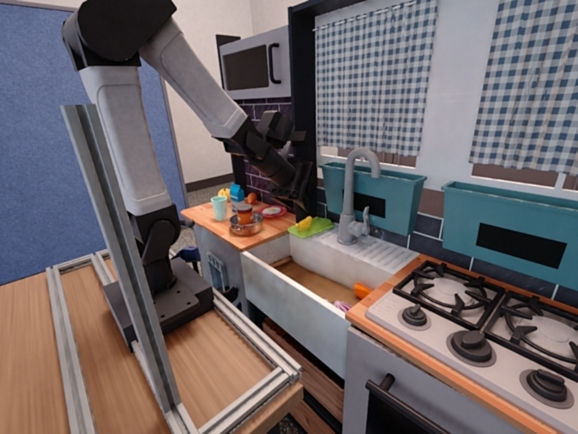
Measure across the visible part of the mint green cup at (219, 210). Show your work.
Physical size ≈ 7.7 cm
Edges: (218, 196), (221, 220)
Size in the image = √((221 − 218)² + (220 − 196)²) = 24 px
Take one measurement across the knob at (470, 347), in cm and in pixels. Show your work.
Physical size ≈ 4.0 cm
Edges: (470, 361), (471, 330)
Size in the image = √((471 − 470)² + (361 − 330)²) = 31 px
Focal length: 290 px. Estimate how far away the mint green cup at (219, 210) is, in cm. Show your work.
Depth = focal length × physical size / size in the image = 290 × 7.7 / 24 = 93.0 cm
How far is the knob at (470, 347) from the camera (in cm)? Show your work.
Depth = focal length × physical size / size in the image = 290 × 4.0 / 31 = 37.4 cm
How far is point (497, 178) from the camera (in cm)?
136.6
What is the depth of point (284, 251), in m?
0.82
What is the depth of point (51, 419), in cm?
33.9
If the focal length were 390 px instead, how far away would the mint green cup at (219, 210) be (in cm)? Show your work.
Depth = focal length × physical size / size in the image = 390 × 7.7 / 24 = 125.1 cm
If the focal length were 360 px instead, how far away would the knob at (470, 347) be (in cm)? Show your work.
Depth = focal length × physical size / size in the image = 360 × 4.0 / 31 = 46.5 cm
